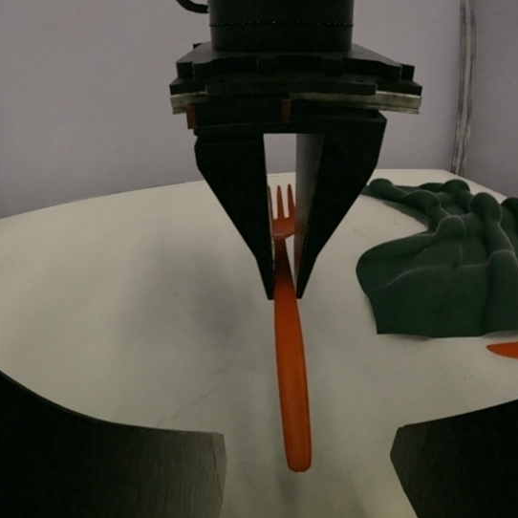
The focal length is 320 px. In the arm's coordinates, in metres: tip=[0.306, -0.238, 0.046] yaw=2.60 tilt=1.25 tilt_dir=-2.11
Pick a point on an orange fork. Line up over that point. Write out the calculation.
Orange fork: pixel (293, 432)
Going straight down, the gripper lands at: (305, 468)
Error right in the picture: about -0.003 m
Error up in the picture: about 0.012 m
Picture right, in the arm's axes = (cos(yaw), sin(yaw)) = (cos(2.60), sin(2.60)) = (-0.857, 0.516)
Picture up, in the arm's axes = (-sin(yaw), cos(yaw)) = (-0.516, -0.857)
Move = error right * picture right + error up * picture up = -0.003 * (-0.857, 0.516) + 0.012 * (-0.516, -0.857) = (-0.004, -0.012) m
New position = tip + move = (0.306, -0.238) + (-0.004, -0.012) = (0.302, -0.250) m
Length of the move = sqrt((-0.004)^2 + (-0.012)^2) = 0.013 m
Lined up already (within 0.02 m)? 0.013 < 0.02, so yes
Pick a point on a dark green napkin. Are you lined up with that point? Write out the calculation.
Dark green napkin: pixel (424, 272)
Going straight down, the gripper lands at: (305, 468)
Error right in the picture: about 0.114 m
Error up in the picture: about 0.162 m
Picture right, in the arm's axes = (cos(yaw), sin(yaw)) = (cos(2.60), sin(2.60)) = (-0.857, 0.516)
Picture up, in the arm's axes = (-sin(yaw), cos(yaw)) = (-0.516, -0.857)
Move = error right * picture right + error up * picture up = 0.114 * (-0.857, 0.516) + 0.162 * (-0.516, -0.857) = (-0.181, -0.080) m
New position = tip + move = (0.306, -0.238) + (-0.181, -0.080) = (0.125, -0.318) m
Length of the move = sqrt((-0.181)^2 + (-0.080)^2) = 0.198 m
Lined up (within 0.02 m)? 0.198 >= 0.02, so no
